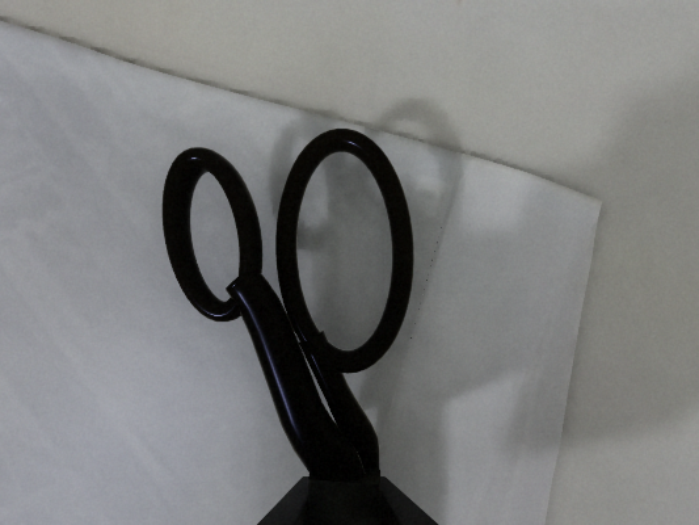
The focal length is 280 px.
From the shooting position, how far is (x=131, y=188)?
0.132 meters

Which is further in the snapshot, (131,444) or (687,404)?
(687,404)

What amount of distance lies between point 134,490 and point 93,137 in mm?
175

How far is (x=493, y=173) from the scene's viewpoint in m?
0.144

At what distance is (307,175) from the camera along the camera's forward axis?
9.8cm

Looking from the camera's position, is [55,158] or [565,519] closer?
[55,158]

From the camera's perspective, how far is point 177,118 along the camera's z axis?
0.134 meters

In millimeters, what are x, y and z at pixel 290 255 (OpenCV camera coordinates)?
(-21, -3, 96)

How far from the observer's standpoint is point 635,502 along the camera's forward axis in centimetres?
15.3

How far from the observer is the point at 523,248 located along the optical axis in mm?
145

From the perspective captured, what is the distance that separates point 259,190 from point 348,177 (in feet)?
0.147

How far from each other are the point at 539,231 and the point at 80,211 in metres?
0.229

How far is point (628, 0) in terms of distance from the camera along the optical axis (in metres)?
0.154

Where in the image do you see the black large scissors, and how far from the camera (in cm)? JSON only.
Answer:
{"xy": [335, 462], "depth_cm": 9.1}

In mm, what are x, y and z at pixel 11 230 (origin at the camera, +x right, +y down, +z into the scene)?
(-167, -16, 128)

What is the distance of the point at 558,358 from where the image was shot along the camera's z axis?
0.148 metres

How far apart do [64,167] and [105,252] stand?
0.047 metres
